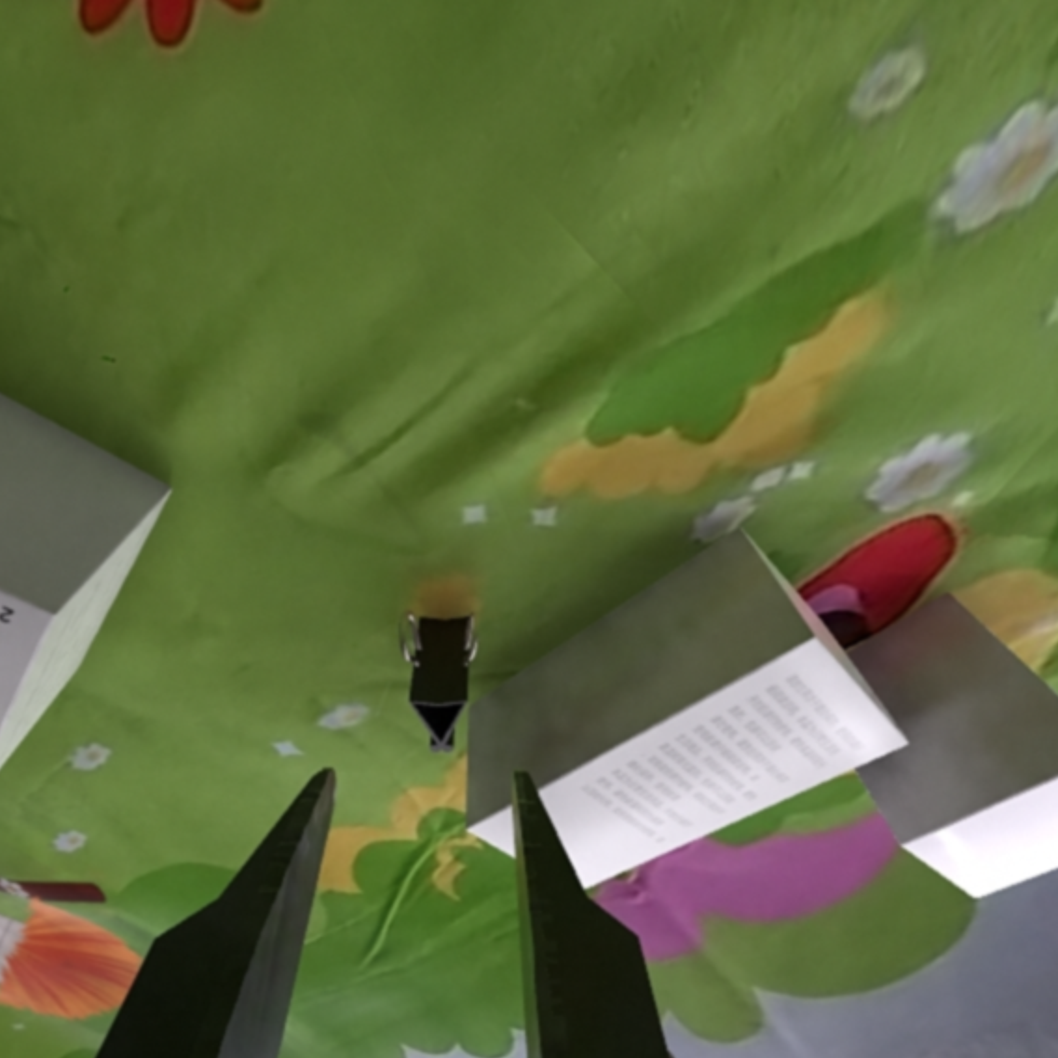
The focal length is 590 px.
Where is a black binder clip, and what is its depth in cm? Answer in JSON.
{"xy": [431, 660], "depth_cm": 13.0}
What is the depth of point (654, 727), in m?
0.111
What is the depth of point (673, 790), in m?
0.121
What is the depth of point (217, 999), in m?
0.062
